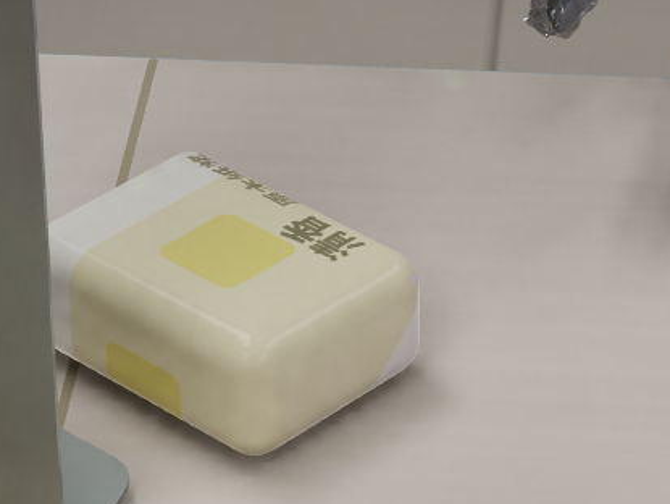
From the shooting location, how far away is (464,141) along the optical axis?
33.53 inches

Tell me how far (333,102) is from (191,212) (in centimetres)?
10.1

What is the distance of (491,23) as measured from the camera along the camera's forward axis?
2.43 m

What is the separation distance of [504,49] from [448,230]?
1585mm

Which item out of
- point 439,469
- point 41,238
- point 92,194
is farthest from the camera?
point 92,194

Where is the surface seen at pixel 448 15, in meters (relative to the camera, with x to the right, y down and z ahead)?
(0.073, -0.154, 2.435)

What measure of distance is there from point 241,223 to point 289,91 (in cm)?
10.6

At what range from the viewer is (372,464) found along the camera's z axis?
747 mm

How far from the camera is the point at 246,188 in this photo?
2.563 feet

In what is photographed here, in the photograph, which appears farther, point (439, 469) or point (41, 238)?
point (439, 469)

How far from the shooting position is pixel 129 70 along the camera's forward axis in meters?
0.88

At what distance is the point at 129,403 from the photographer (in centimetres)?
76.6

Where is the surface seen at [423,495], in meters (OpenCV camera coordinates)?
(0.017, 0.048, 0.739)

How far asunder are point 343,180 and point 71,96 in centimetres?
7.3

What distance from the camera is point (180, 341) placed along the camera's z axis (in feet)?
2.44

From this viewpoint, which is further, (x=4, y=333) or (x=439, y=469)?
(x=439, y=469)

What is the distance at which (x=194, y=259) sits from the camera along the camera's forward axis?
75.9 centimetres

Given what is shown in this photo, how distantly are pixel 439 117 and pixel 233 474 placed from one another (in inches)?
5.70

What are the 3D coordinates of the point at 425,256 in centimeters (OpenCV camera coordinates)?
(2.0, 0.1, 81.1)

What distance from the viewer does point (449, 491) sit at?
0.74 metres

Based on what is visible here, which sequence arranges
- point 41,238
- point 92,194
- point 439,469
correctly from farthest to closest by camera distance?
point 92,194
point 439,469
point 41,238

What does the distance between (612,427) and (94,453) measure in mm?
104
